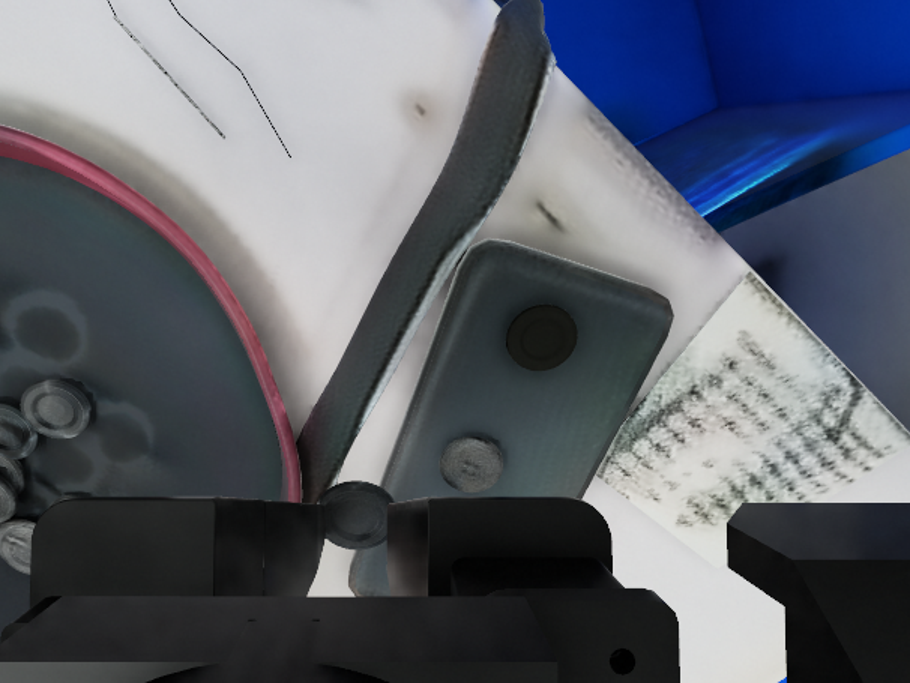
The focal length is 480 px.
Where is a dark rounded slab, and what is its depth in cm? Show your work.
Position in the image: (544, 418)
Opposite edges: (425, 359), (618, 429)
Size in the image = √((618 - 425)² + (429 - 359)²) = 205 px
Real size ≈ 8.0 cm
Depth = focal length · real size / size in the image = 480 · 8.0 / 205 = 18.7 cm
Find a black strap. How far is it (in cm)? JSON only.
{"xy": [494, 152], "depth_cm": 15.3}
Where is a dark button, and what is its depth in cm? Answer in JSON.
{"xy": [364, 521], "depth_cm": 14.4}
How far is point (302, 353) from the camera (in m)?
0.181
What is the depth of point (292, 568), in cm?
10.9
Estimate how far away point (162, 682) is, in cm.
3.9
